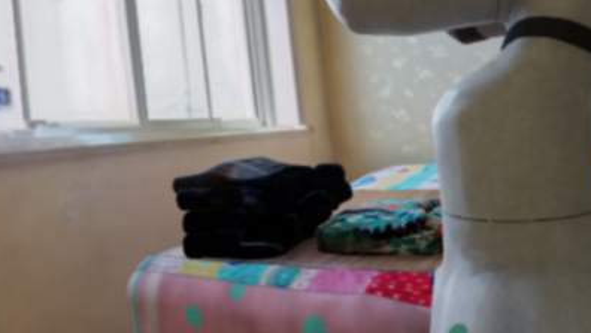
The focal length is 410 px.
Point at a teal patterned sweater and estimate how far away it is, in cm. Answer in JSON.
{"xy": [414, 233], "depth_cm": 68.1}
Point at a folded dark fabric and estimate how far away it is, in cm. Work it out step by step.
Pixel: (241, 172)
Endpoints: (173, 182), (298, 165)
Apparent size = √((298 − 173)² + (182 − 165)²) = 126 px
Physical size ≈ 26.6 cm
Distance = focal length × physical size / apparent size = 410 × 26.6 / 126 = 86.6 cm
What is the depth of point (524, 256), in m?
0.25
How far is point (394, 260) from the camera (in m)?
0.69
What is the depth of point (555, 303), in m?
0.23
